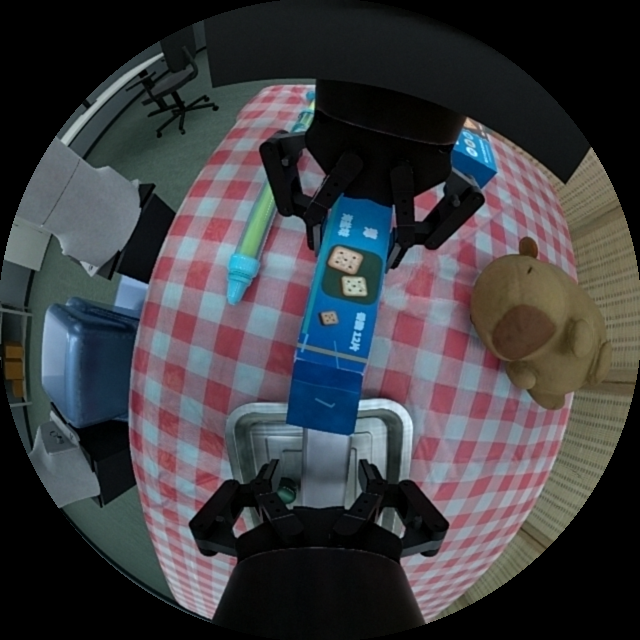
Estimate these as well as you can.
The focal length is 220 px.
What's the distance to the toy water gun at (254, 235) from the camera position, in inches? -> 7.8 inches
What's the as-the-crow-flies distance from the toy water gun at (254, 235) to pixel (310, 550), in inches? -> 9.0 inches
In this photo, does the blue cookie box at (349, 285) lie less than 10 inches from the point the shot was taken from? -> Yes
